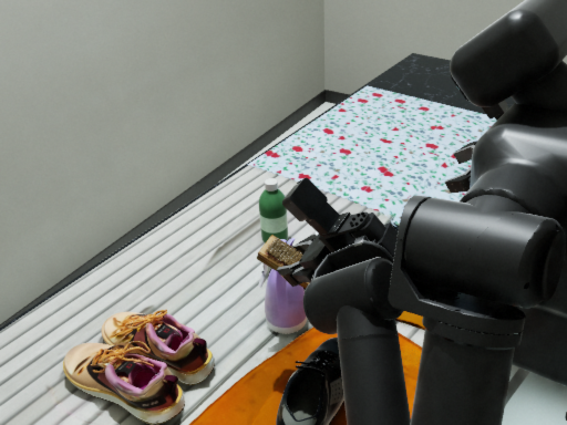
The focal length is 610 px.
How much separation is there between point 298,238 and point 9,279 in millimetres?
1299

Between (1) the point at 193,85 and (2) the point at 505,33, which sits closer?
(2) the point at 505,33

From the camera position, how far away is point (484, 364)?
0.56m

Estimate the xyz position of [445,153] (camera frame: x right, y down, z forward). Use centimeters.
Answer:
(46.5, -17.0, 175.4)

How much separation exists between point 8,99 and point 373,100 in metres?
1.22

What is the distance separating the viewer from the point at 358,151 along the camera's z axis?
179.0cm

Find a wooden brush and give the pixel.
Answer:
(276, 247)

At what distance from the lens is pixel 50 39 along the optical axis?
6.864 ft

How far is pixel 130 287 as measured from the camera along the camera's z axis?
1347 millimetres

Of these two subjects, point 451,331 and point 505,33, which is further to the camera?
point 505,33

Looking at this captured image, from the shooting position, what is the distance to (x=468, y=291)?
1.879ft

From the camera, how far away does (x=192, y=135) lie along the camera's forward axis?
9.437 feet

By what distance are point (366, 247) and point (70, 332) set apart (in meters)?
0.72

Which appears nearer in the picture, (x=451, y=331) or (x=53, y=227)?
(x=451, y=331)

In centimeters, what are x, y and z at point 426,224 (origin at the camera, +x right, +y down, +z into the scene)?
(13.6, 1.1, 58.3)

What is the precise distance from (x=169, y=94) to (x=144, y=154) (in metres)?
0.28

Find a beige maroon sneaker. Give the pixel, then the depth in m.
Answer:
[114, 368], 1.064 m

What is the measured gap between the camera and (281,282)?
1.15 metres

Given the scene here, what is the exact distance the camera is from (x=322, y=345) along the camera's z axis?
1.11 metres
